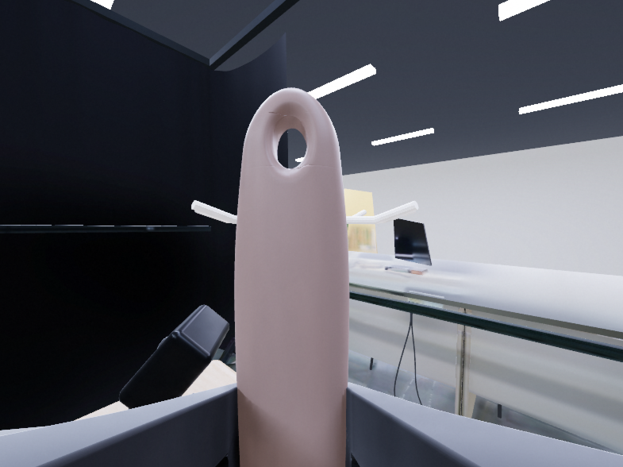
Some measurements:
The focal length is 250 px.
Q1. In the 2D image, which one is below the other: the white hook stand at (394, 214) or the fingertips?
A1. the fingertips

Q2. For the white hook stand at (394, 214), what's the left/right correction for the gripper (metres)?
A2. right: 0.037

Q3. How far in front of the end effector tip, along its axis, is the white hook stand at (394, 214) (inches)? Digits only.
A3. 1.4

